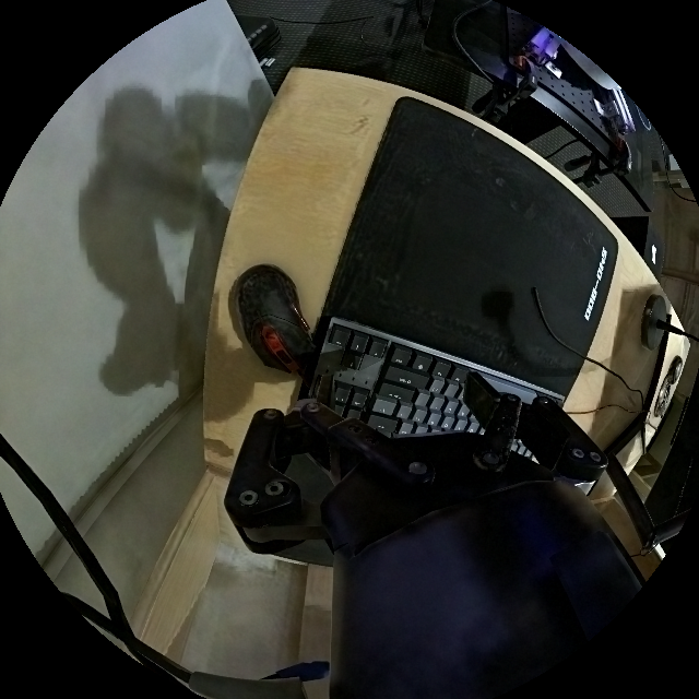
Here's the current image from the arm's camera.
**Question:** Range to the black computer mouse at (273, 330)?
A) 0.121 meters B) 0.242 meters
**Answer:** B

**Question:** Please report the distance between the lens and pixel (215, 328).
A) 0.151 meters B) 0.517 meters C) 0.081 meters D) 0.279 meters
**Answer:** D

**Question:** Tell which is farther away: pixel (548, 295) or pixel (212, 188).
A) pixel (212, 188) B) pixel (548, 295)
**Answer:** A

**Question:** Estimate the distance from the camera to pixel (415, 260).
A) 0.255 meters B) 0.125 meters C) 0.030 meters D) 0.061 meters
**Answer:** A

**Question:** Camera-to-pixel (347, 359) range?
A) 0.257 meters B) 0.144 meters
**Answer:** A

**Question:** Determine whether pixel (301, 484) is located at a distance greater than 0.7 meters from the camera.
A) No B) Yes
**Answer:** A

**Question:** What's the distance to pixel (537, 202) from the camera position?
A) 0.143 meters B) 0.359 meters C) 0.227 meters
**Answer:** C

